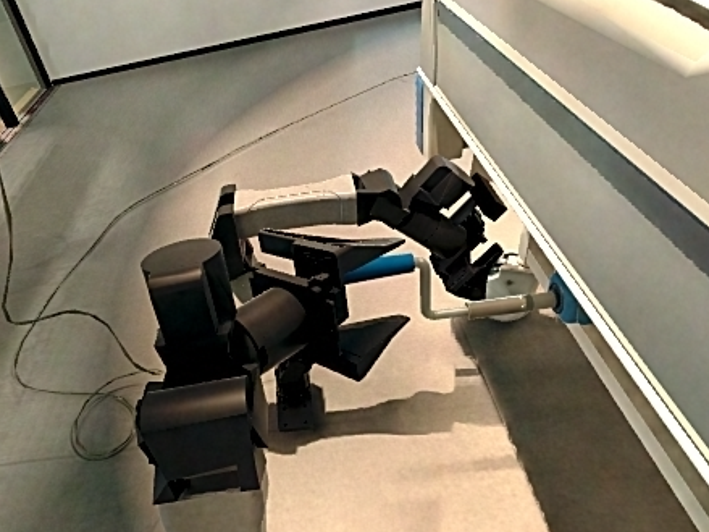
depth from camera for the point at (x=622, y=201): 396 mm
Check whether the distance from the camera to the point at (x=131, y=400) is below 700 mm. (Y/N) N
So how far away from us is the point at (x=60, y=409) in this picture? 1054 mm
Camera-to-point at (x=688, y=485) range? 675 mm
